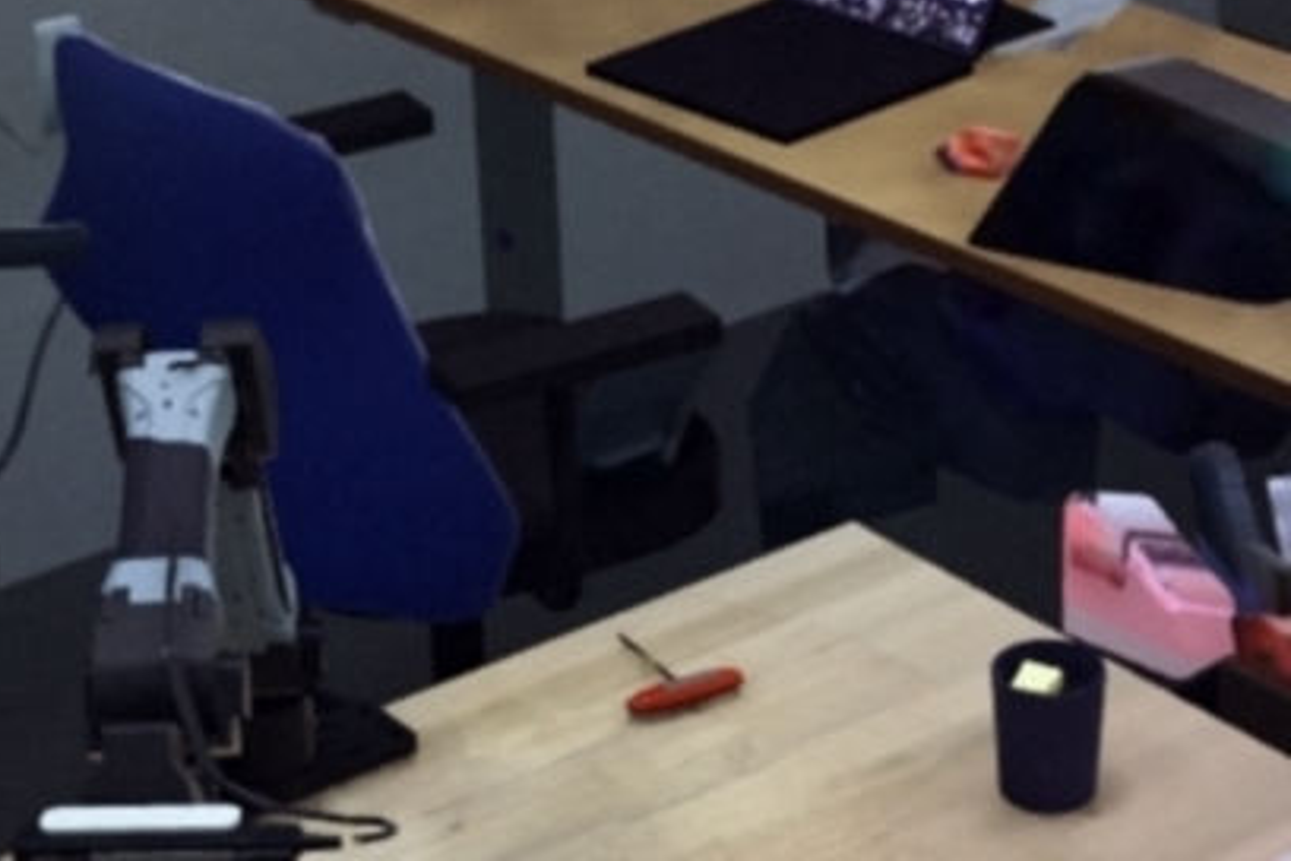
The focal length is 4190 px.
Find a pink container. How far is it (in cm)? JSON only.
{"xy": [1140, 590], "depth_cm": 307.8}
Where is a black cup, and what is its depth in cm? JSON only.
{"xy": [1042, 739], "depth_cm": 263.7}
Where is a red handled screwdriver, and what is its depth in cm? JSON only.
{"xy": [688, 688], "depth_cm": 280.3}
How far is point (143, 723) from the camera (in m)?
2.167
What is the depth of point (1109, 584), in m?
3.099
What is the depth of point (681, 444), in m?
3.974
